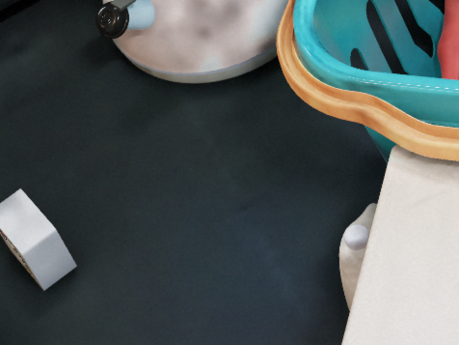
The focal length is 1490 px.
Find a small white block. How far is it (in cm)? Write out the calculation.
Location: (46, 255)
Edges: (3, 200), (61, 277)
Apparent size = √((61 - 3)² + (277 - 200)²) = 96 px
True size ≈ 5.0 cm
Distance = focal length · true size / apparent size = 1490 · 5.0 / 96 = 77.6 cm
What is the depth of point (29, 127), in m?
0.848
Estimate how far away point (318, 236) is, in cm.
76.1
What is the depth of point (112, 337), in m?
0.746
